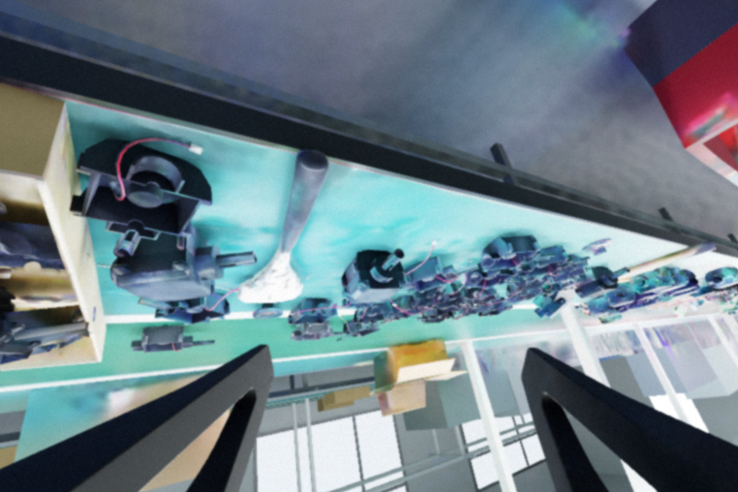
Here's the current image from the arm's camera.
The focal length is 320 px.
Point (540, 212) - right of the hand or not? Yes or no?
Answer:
yes
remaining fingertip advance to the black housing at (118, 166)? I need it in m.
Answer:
Something like 0.103 metres.
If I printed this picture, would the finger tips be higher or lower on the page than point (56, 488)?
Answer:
The finger tips are higher in the picture.
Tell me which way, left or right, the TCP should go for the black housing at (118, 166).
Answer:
Hmm, left.
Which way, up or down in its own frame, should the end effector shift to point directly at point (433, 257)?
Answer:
You'd move down.
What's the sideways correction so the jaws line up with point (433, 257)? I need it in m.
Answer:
Should be 0.061 metres to the right.
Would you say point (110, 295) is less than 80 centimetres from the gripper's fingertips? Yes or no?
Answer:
yes
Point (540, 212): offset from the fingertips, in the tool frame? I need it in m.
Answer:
The gripper should go 0.191 metres to the right, 0.037 metres down and 0.319 metres forward.
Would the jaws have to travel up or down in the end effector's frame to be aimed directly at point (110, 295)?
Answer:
The gripper should go down.
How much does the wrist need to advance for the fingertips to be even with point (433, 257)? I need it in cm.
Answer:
Estimated 35.2 centimetres.
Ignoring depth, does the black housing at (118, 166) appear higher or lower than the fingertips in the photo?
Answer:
The black housing at (118, 166) is higher in the photo.
